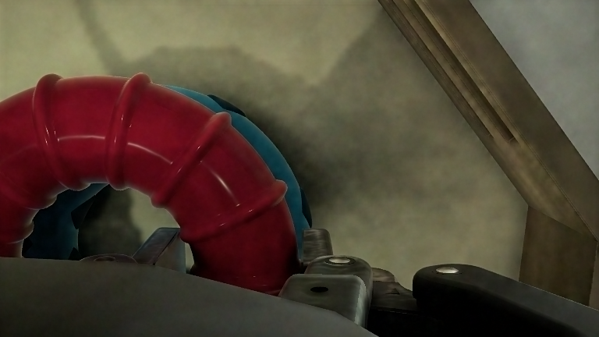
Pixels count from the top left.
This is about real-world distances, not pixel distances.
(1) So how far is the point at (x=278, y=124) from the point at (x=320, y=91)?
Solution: 1.7 centimeters
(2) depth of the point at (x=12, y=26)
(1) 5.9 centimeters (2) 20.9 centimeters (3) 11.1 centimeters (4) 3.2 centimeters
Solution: (2) 20.9 centimeters
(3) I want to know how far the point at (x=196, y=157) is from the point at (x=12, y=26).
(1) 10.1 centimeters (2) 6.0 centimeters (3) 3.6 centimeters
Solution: (1) 10.1 centimeters
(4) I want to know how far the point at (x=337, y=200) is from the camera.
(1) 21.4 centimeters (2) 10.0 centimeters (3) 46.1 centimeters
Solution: (1) 21.4 centimeters
